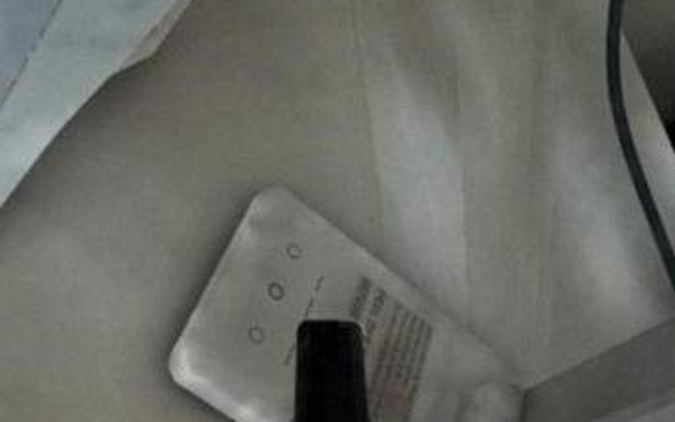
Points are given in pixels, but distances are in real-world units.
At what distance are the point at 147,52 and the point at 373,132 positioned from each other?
0.147 meters

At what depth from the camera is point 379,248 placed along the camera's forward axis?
14.93 inches

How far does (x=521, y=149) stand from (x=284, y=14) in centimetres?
18.9

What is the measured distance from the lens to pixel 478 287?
413 millimetres

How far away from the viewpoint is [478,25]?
54.0cm

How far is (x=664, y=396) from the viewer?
255 millimetres

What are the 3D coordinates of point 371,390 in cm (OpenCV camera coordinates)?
(1.5, 7.7, 31.4)

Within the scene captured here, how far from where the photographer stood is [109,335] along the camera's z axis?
0.270 m

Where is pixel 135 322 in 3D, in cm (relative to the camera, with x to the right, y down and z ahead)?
(-7.7, 4.3, 27.9)

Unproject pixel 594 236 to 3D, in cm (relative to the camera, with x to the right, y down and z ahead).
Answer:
(17.4, 1.8, 51.3)

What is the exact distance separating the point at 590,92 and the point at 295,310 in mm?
390

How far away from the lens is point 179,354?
0.887 ft

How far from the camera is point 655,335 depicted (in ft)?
0.907

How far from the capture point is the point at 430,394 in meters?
0.334

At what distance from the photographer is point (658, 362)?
266 millimetres

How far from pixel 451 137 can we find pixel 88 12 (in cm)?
32.4
